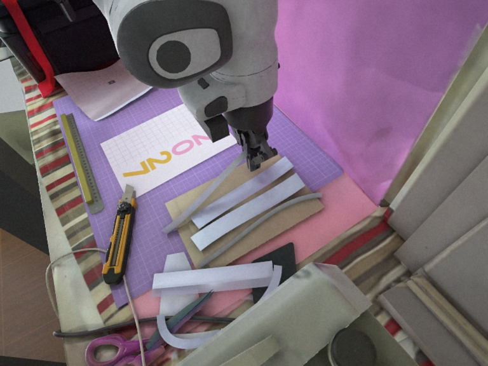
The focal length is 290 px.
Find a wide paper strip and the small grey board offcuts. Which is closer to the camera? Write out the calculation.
Wide paper strip: pixel (258, 273), depth ≈ 42.8 cm
Small grey board offcuts: pixel (419, 326), depth ≈ 37.0 cm
Depths: 37.0 < 42.8
Closer to the camera: small grey board offcuts
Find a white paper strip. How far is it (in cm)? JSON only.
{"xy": [233, 166], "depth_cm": 50.1}
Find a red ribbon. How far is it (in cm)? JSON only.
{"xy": [13, 9], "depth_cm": 64.3}
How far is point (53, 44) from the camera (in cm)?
72.9
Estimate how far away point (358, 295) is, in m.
0.239
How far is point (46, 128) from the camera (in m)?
0.703
